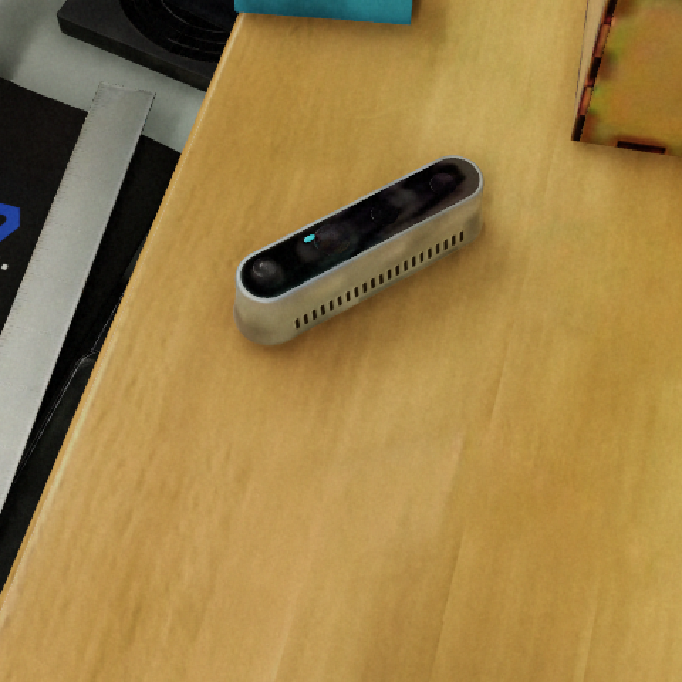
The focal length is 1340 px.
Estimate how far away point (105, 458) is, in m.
0.400
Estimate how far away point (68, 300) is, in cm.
55.7
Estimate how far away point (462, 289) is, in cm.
43.6
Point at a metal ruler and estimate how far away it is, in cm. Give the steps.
Pixel: (111, 155)
Edges: (7, 317), (65, 338)
Size in the image = sqrt((65 - 7)^2 + (338 - 317)^2) = 62 px
Actual size: about 2.6 cm
Depth = focal length * actual size / size in the image = 1340 * 2.6 / 62 = 56.2 cm
